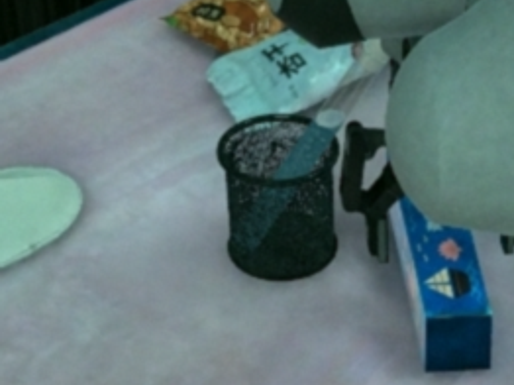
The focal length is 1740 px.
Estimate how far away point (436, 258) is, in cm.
126.7
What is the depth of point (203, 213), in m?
1.385
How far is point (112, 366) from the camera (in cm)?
124.6
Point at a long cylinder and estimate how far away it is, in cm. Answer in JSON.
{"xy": [326, 128], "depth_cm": 128.4}
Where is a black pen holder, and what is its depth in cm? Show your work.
Location: (291, 252)
Edges: (277, 114), (277, 280)
Apparent size = 280 - 114 = 166 px
Real size ≈ 12.6 cm
Depth = focal length × real size / apparent size = 1740 × 12.6 / 166 = 132.1 cm
